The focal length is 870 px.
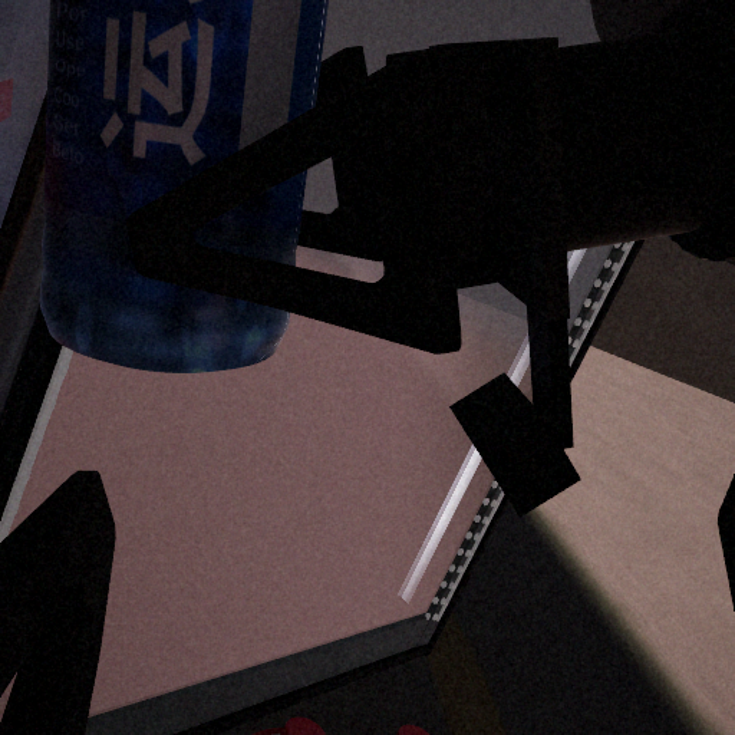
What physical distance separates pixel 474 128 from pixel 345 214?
9.9 cm

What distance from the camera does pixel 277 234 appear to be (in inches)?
8.89

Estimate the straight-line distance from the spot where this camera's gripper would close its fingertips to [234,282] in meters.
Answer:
0.100

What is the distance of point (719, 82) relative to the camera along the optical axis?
0.232m

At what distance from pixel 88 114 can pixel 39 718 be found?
142mm

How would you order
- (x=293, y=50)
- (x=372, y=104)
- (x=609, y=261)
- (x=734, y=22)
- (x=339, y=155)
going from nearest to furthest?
(x=372, y=104), (x=293, y=50), (x=734, y=22), (x=339, y=155), (x=609, y=261)

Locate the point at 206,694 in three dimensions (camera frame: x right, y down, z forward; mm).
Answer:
(-190, 384, 1029)

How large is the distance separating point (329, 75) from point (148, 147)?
8.7cm

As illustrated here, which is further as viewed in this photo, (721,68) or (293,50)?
(721,68)

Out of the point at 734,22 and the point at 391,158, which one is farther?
the point at 734,22

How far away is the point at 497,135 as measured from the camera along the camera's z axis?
0.747 feet

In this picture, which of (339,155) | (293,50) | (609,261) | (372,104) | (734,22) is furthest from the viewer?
(609,261)

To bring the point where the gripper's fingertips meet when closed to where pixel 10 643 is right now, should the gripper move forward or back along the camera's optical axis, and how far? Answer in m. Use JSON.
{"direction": "back", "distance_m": 0.031}

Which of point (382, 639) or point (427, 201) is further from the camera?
point (382, 639)

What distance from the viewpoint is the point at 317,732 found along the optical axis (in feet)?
3.306

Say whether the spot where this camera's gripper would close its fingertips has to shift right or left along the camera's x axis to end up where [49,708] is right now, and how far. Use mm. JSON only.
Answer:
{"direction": "left", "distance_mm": 47}

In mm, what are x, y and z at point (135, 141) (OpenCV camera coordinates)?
(-54, -52, 202)

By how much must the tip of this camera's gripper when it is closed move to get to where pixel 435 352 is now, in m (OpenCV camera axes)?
(0.009, -0.021, 0.082)

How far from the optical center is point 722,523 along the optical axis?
12.5 cm

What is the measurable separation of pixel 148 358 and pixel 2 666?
0.438ft

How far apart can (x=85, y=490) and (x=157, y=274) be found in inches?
4.02

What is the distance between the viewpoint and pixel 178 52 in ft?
0.642

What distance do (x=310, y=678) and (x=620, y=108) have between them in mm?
1108

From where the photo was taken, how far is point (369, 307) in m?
0.206

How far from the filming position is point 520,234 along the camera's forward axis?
0.731ft

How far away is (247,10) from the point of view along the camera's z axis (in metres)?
0.197

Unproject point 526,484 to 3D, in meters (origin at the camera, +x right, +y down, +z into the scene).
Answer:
(0.048, 0.035, 0.263)
